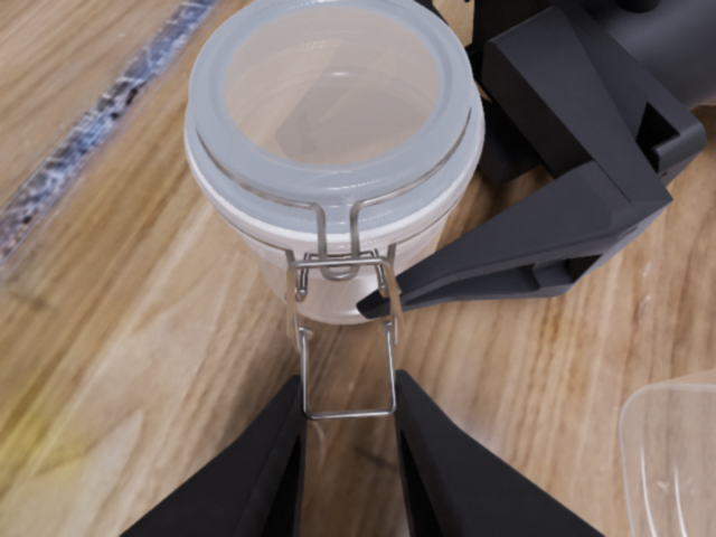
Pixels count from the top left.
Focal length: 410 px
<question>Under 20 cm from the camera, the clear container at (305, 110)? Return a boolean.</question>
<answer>True</answer>
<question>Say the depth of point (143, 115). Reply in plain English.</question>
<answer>21.2 cm, roughly.</answer>
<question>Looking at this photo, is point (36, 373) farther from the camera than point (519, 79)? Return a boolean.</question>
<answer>True</answer>
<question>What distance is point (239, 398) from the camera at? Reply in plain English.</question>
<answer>15.4 cm or so.</answer>
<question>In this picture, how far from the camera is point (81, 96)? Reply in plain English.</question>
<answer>Roughly 21.8 cm.</answer>
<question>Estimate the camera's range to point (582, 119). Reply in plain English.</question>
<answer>Approximately 11.0 cm.</answer>
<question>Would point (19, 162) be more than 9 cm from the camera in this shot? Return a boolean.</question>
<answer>True</answer>
